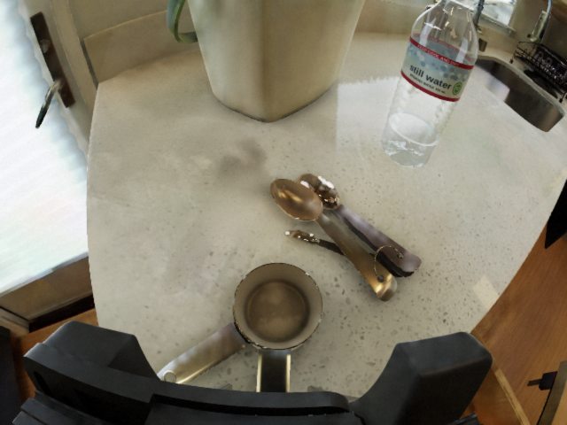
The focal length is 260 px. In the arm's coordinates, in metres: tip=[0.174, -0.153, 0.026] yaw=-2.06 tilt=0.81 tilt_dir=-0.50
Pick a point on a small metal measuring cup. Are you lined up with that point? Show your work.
Small metal measuring cup: at (288, 313)
Going straight down, the gripper lands at: (270, 388)
Gap right in the image ≈ 0.013 m
Gap up in the image ≈ 0.053 m
Image right, in the arm's axes = (cos(yaw), sin(yaw)) = (cos(-2.06), sin(-2.06)) = (-0.470, -0.883)
Image up, in the arm's axes = (-sin(yaw), cos(yaw)) = (0.883, -0.470)
Move = gap right × image right + gap up × image up = 0.013 × (-0.470, -0.883) + 0.053 × (0.883, -0.470) = (0.041, -0.036) m
Goal = tip + move = (0.174, -0.153) + (0.041, -0.036) = (0.215, -0.189) m
Distance to move = √(0.041² + (-0.036)²) = 0.055 m
Lined up (within 0.02 m)? 0.055 ≥ 0.02, so no
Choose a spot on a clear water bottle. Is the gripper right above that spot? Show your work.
Clear water bottle: at (449, 26)
Going straight down, the gripper lands at: (270, 388)
Gap right in the image ≈ 0.133 m
Gap up in the image ≈ 0.212 m
Image right, in the arm's axes = (cos(yaw), sin(yaw)) = (cos(-2.06), sin(-2.06)) = (-0.470, -0.883)
Image up, in the arm's axes = (-sin(yaw), cos(yaw)) = (0.883, -0.470)
Move = gap right × image right + gap up × image up = 0.133 × (-0.470, -0.883) + 0.212 × (0.883, -0.470) = (0.125, -0.217) m
Goal = tip + move = (0.174, -0.153) + (0.125, -0.217) = (0.299, -0.370) m
Distance to move = √(0.125² + (-0.217)²) = 0.250 m
Lined up (within 0.02 m)? 0.250 ≥ 0.02, so no
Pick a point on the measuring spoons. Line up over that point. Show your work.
Measuring spoons: at (313, 198)
Going straight down, the gripper lands at: (270, 388)
Gap right in the image ≈ 0.035 m
Gap up in the image ≈ 0.152 m
Image right, in the arm's axes = (cos(yaw), sin(yaw)) = (cos(-2.06), sin(-2.06)) = (-0.470, -0.883)
Image up, in the arm's axes = (-sin(yaw), cos(yaw)) = (0.883, -0.470)
Move = gap right × image right + gap up × image up = 0.035 × (-0.470, -0.883) + 0.152 × (0.883, -0.470) = (0.118, -0.102) m
Goal = tip + move = (0.174, -0.153) + (0.118, -0.102) = (0.292, -0.255) m
Distance to move = √(0.118² + (-0.102)²) = 0.156 m
Lined up before moving (within 0.02 m)? 0.156 ≥ 0.02, so no
